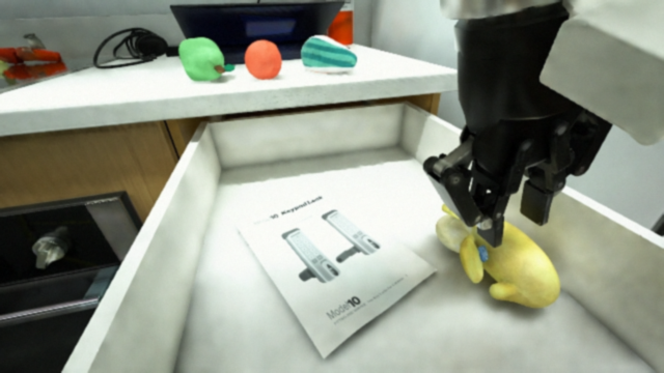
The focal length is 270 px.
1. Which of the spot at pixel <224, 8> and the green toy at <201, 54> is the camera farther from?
spot at pixel <224, 8>
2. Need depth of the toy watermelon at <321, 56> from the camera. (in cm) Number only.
42.1
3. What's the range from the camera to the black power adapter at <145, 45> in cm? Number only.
70.0
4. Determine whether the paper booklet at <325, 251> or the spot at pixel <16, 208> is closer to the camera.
paper booklet at <325, 251>
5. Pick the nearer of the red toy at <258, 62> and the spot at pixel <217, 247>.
spot at pixel <217, 247>
